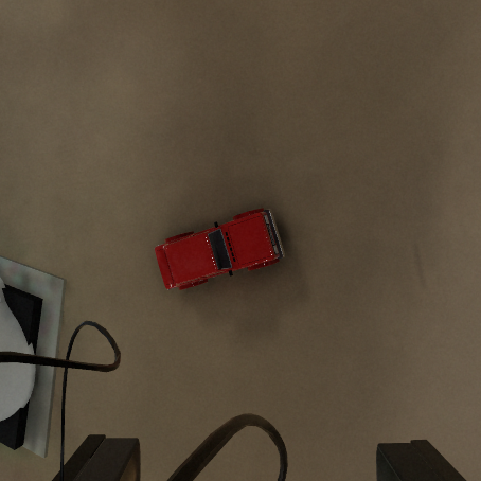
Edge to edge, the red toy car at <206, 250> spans 3.9 cm.
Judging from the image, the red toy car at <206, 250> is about 11.0 cm long.
